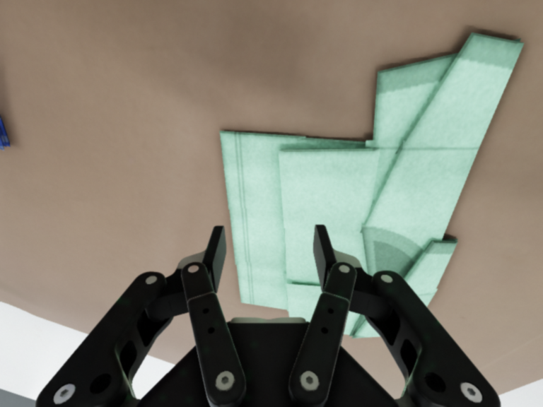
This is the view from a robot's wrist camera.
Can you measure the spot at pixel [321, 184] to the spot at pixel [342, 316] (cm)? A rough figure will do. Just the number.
15

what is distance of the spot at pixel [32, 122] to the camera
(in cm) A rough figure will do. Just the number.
27

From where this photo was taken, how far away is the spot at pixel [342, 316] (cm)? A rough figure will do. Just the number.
10

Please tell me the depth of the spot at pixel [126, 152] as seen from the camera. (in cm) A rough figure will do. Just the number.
27

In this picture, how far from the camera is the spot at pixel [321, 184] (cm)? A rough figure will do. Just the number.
23

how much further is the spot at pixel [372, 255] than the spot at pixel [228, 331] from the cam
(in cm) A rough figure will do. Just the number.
17

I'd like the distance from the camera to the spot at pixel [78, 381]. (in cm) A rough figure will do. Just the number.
8

